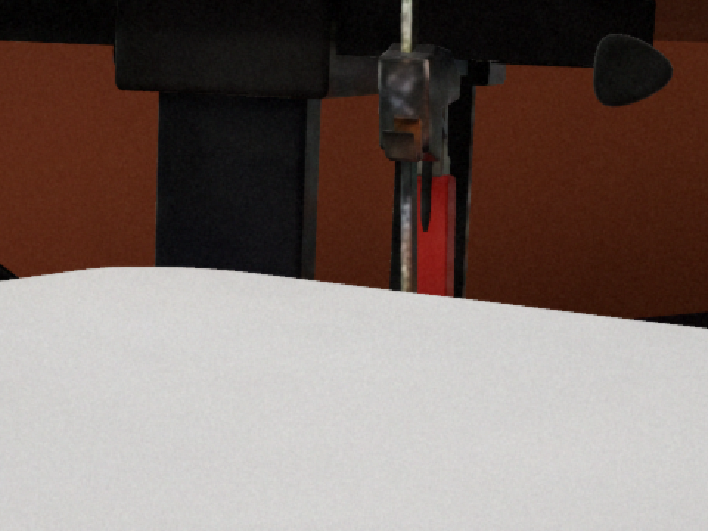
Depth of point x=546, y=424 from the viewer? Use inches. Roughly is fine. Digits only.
13

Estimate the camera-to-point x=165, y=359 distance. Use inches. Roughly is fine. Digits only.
15

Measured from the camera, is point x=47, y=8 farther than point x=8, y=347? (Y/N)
Y

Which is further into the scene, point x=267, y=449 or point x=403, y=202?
point x=403, y=202

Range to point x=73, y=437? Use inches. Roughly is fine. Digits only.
12

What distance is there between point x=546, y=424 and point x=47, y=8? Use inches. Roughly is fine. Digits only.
19

